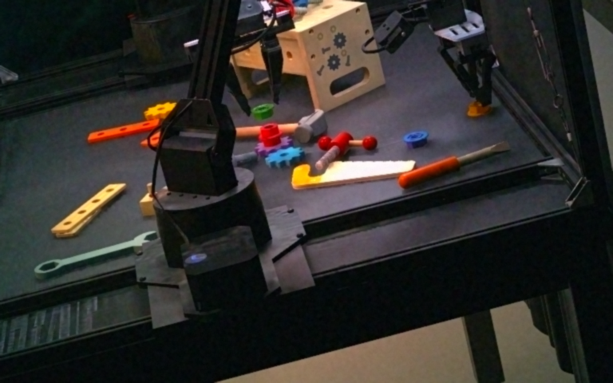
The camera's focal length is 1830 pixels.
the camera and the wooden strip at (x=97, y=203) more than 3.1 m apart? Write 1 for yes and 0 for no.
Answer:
0
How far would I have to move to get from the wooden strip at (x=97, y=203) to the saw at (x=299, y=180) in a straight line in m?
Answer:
0.29 m
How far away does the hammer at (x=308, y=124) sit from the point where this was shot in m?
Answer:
2.54 m
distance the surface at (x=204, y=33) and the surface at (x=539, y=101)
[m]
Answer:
0.47 m
